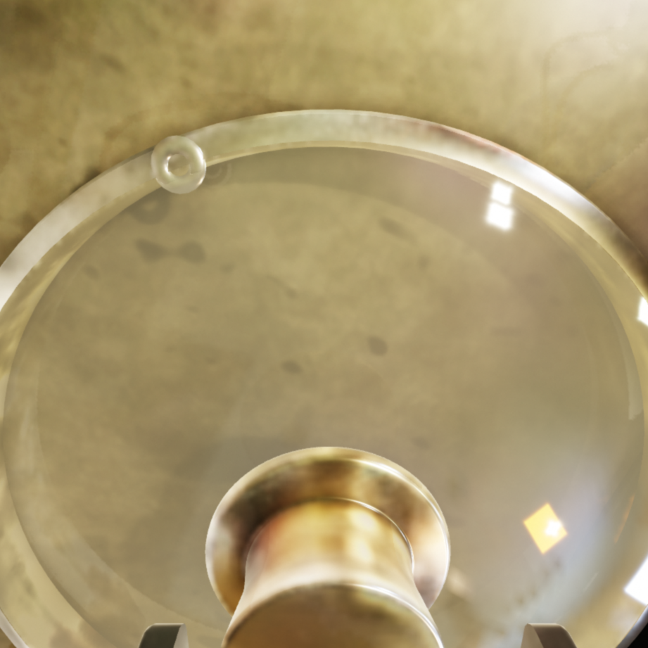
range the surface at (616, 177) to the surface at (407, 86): 56 mm
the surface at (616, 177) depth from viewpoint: 117 mm
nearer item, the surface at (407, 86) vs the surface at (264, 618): the surface at (264, 618)
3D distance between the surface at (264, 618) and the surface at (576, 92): 126 mm
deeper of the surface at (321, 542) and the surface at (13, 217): the surface at (13, 217)
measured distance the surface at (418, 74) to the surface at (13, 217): 100 mm
